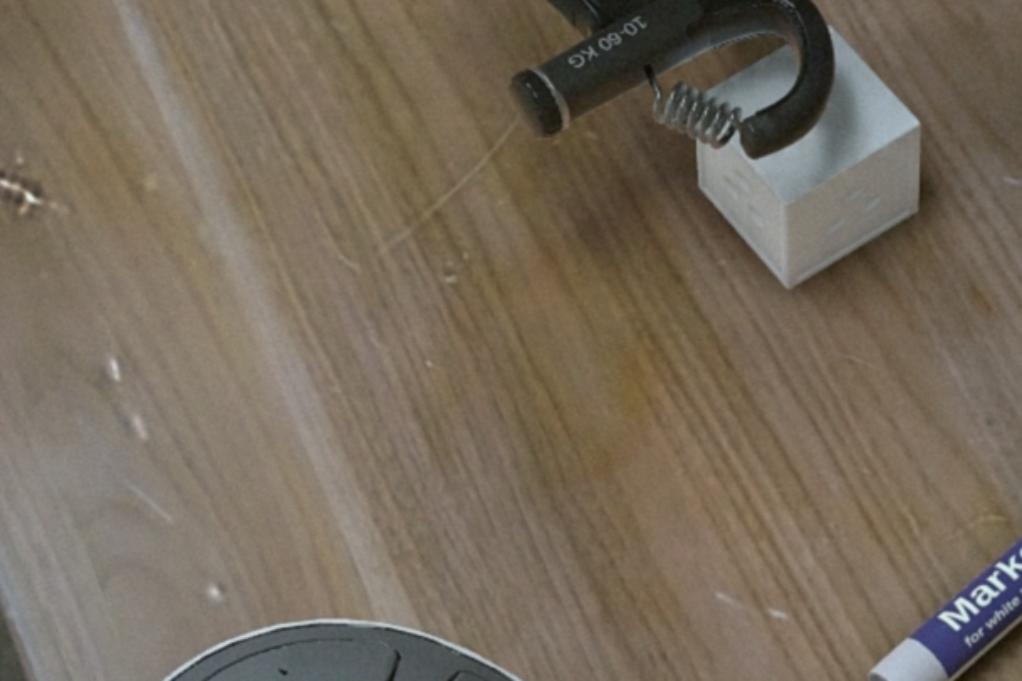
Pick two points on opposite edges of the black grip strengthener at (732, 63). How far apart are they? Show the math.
Actual size ≈ 9.1 cm
Edge pixels: (543, 63), (835, 63)
Size in pixels = 835 − 543 = 292 px
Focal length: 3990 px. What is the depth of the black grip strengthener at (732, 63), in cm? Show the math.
Distance = focal length × actual size ÷ size in pixels = 3990 × 9.1 ÷ 292 = 124.3 cm
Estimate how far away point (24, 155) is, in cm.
136.3
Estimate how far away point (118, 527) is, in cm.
128.1
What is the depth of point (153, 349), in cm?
131.7
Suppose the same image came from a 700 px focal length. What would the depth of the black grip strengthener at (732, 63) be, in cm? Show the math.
Distance = focal length × actual size ÷ size in pixels = 700 × 9.1 ÷ 292 = 21.8 cm
